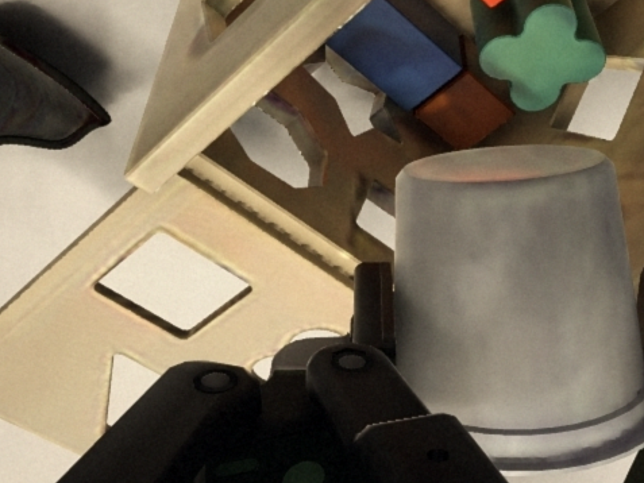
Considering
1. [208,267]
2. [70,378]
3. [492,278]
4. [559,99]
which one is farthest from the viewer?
[208,267]

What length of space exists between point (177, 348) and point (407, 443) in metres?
0.196

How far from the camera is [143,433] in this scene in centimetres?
10.7

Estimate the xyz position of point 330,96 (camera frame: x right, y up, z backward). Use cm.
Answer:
(0.3, 5.0, -30.3)

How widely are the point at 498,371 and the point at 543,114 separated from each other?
20.8 cm

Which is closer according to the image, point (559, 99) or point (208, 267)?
point (559, 99)

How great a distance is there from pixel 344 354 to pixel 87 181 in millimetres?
310

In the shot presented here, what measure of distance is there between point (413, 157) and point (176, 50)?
10.8cm

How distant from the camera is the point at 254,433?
11.7cm

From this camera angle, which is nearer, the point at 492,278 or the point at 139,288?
the point at 492,278

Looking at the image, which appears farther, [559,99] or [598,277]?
[559,99]

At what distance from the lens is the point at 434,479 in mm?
91

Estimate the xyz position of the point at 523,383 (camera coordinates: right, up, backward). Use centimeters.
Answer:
(3.1, -2.2, -13.8)

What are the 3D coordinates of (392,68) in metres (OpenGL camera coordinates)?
(0.026, 0.063, -0.321)

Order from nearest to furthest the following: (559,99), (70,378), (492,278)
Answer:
(492,278) < (70,378) < (559,99)

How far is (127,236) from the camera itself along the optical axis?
251mm

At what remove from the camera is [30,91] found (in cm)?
36.4

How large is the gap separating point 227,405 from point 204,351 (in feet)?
0.574

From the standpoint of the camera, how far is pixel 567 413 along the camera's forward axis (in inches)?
5.45

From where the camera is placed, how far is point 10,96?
36.6cm

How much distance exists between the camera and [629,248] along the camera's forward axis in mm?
260

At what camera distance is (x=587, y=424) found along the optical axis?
13.9 cm

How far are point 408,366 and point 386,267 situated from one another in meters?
0.019
